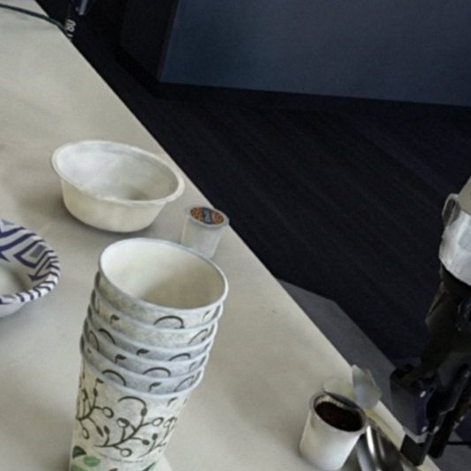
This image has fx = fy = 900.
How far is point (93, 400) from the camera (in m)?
0.610
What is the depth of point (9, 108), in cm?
126.3
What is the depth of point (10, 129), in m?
1.199
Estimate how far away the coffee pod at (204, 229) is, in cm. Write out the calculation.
True size ≈ 4.2 cm
Edge pixels: (185, 221), (220, 237)
Size in pixels = √((220 − 185)² + (237 − 221)²) = 38 px
Depth = focal length × true size / size in pixels = 900 × 4.2 / 38 = 99.5 cm
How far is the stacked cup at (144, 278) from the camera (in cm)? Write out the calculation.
True size ≈ 8.4 cm
Edge pixels: (98, 267), (224, 299)
Size in pixels = √((224 − 98)² + (299 − 267)²) = 130 px
Depth = focal length × true size / size in pixels = 900 × 8.4 / 130 = 58.2 cm
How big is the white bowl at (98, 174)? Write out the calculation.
True size ≈ 13.1 cm
Edge pixels: (54, 171), (170, 200)
Size in pixels = √((170 − 54)² + (200 − 171)²) = 120 px
